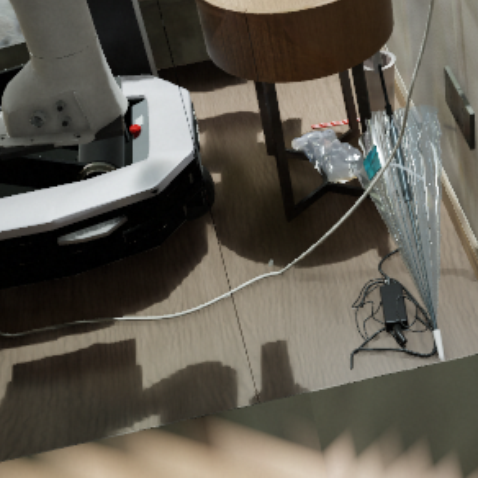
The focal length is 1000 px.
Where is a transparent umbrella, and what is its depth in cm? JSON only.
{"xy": [400, 197], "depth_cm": 200.2}
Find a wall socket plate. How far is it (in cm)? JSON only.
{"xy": [468, 130], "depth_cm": 184.2}
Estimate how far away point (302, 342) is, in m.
1.96
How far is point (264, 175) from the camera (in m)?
2.38
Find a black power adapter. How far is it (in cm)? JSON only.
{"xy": [385, 295], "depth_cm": 199.3}
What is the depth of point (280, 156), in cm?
211.9
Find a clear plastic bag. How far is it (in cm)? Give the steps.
Pixel: (313, 146)
Opposite edges: (316, 168), (339, 141)
Span in the image = √((339 − 316)² + (168 − 141)²) = 35 px
True span ≈ 8.5 cm
Depth = focal length × true span ÷ span in the image = 1000 × 8.5 ÷ 35 = 242.9 cm
